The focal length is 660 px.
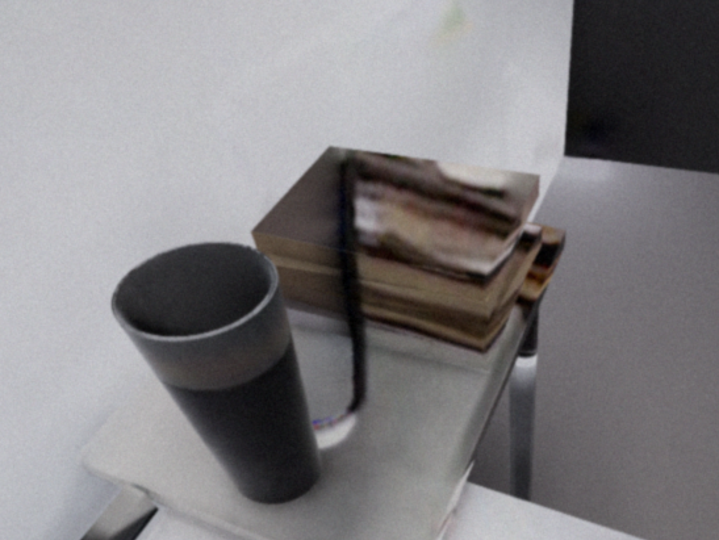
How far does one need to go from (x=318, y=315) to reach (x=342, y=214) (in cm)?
7.7

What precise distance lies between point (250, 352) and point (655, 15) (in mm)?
1639

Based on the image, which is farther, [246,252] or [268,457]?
[268,457]

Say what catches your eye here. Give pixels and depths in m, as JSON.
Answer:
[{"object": "black cup", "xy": [192, 347], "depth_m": 0.294}, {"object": "grey stand", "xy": [380, 499], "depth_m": 0.393}]

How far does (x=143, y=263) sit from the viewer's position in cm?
34.1

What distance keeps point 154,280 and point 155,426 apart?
6.30 inches

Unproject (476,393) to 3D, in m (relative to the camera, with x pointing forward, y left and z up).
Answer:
(0.439, -0.079, -0.084)

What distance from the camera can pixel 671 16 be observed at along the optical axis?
1591 millimetres

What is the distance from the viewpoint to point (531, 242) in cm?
48.7

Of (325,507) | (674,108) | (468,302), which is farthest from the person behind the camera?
(674,108)

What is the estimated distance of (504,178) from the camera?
48.8 cm

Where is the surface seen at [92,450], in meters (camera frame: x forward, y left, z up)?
(0.456, 0.184, -0.125)

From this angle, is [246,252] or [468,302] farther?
[468,302]

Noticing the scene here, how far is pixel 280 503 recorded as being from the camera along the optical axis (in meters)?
0.402

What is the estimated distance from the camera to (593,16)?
1.674 metres

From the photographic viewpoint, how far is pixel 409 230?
18.06 inches

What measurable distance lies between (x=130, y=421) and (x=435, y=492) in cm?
22.4

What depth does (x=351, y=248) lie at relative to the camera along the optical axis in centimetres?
45.4
